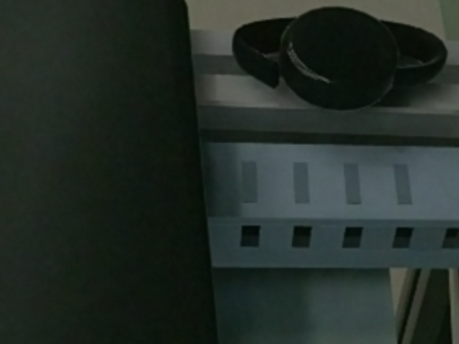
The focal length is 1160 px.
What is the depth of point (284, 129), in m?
0.333
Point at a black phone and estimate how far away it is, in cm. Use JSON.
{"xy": [111, 275], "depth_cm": 26.8}
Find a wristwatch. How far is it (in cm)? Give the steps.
Location: (323, 49)
Edges: (237, 29), (423, 83)
Span in the image = √((423 − 237)² + (83 − 29)²) = 194 px
Actual span ≈ 5.5 cm
Depth = focal length × actual span / span in the image = 1160 × 5.5 / 194 = 32.9 cm
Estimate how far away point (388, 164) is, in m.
0.324
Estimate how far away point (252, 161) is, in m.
0.320
